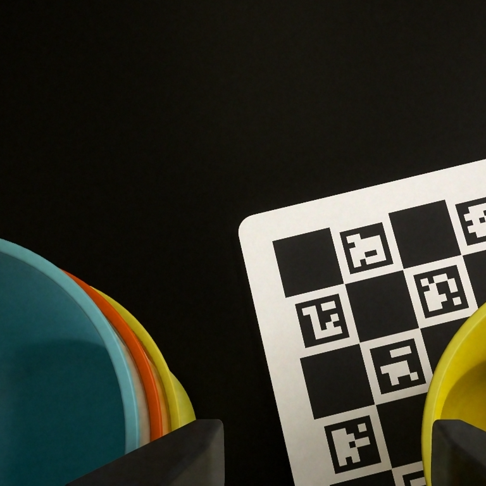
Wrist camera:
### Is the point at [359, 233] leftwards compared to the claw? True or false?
false

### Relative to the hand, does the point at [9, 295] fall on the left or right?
The side of the gripper that the point at [9, 295] is on is the left.

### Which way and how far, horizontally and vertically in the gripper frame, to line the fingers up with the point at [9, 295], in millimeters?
The alignment correction needed for the point at [9, 295] in the gripper's own frame is 69mm to the left and 11mm up.

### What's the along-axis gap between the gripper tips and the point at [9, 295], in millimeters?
Along where the gripper points, the separation between its tips and the point at [9, 295] is 56mm.

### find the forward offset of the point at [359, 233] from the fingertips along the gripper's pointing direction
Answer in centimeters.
Ignoring sideways offset, the point at [359, 233] is ahead of the fingertips along the tool axis by 14.5cm.

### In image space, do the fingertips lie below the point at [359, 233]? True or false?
True.

